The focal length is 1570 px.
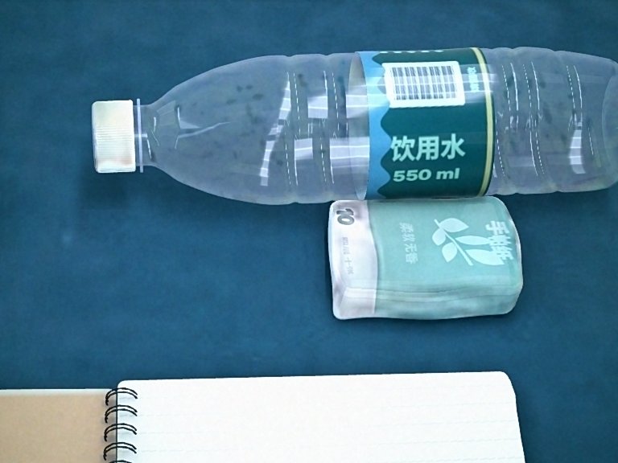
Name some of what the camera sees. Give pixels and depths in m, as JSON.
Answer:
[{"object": "clear water bottle", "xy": [344, 134], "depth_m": 0.649}]

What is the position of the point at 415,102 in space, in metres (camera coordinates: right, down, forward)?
(0.044, -0.054, 0.652)

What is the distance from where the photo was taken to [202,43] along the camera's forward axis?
0.77 m

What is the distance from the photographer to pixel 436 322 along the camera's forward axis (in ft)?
2.13

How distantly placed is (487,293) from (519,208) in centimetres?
6.9

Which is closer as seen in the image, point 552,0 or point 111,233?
point 111,233

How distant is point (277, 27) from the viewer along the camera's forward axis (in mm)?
779

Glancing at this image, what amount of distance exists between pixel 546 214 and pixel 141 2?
237mm

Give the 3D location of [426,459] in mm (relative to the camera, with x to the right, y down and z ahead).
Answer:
(44, 86, 590)

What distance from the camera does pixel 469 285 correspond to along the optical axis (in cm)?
64.1

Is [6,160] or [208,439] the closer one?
[208,439]

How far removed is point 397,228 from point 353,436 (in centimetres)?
10.4

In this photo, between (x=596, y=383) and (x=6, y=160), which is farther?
(x=6, y=160)

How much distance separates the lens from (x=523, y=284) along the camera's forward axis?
2.185 feet

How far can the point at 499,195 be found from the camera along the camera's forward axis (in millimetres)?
703

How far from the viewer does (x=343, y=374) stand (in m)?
0.63

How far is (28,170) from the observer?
2.300ft

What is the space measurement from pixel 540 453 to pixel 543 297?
8.1 cm
